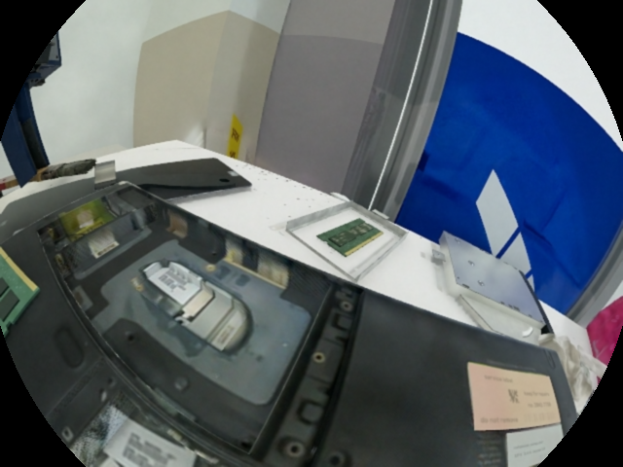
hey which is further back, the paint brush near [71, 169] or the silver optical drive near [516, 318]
the silver optical drive
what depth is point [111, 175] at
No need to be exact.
roughly 6 inches
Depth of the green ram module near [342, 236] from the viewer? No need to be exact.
roughly 7 inches
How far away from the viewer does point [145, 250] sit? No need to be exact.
roughly 3 inches
